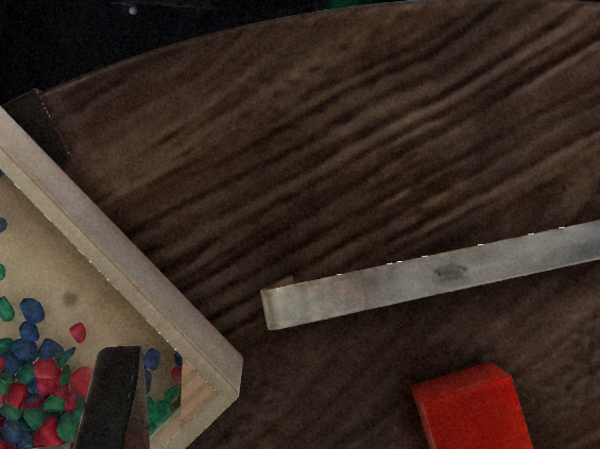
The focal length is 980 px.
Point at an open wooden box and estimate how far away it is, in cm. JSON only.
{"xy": [51, 252], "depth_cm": 32.6}
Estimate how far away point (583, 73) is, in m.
0.335
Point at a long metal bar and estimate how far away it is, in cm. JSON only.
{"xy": [577, 246], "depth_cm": 30.5}
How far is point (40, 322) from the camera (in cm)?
32.6
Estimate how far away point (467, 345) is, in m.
0.335
